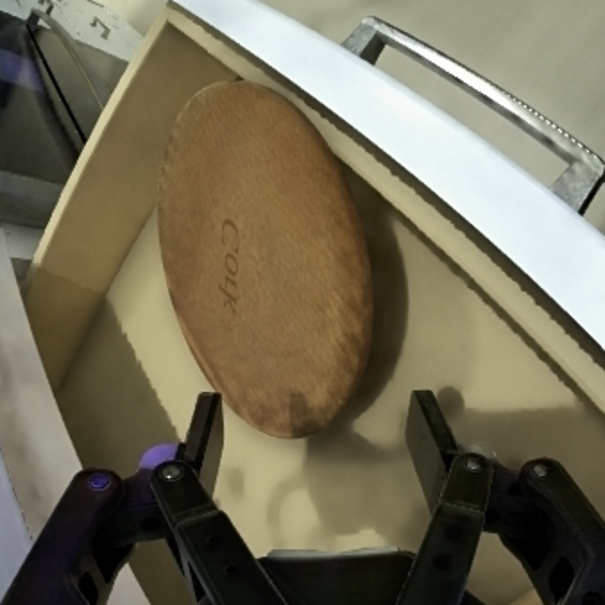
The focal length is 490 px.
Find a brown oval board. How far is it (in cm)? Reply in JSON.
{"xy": [258, 321], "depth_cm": 23.6}
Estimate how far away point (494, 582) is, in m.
0.181
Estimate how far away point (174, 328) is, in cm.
34.0
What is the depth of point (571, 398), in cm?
17.7
